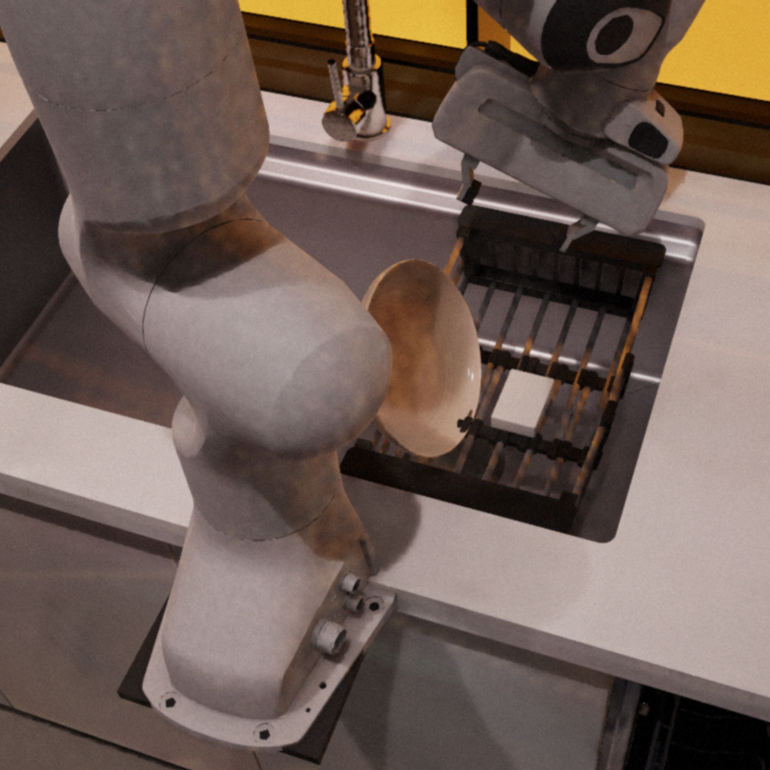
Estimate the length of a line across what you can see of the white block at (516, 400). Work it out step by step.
True size ≈ 4.8 cm
Edge pixels: (500, 394), (544, 411)
Size in pixels = √((544 - 500)² + (411 - 394)²) = 47 px
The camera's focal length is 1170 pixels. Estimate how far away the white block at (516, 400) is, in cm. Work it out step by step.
Depth = focal length × true size / size in pixels = 1170 × 4.8 / 47 = 119.5 cm
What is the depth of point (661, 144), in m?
0.926
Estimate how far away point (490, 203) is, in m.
1.272
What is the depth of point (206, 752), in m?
1.536
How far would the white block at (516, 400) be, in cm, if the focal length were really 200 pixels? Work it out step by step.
Depth = focal length × true size / size in pixels = 200 × 4.8 / 47 = 20.4 cm
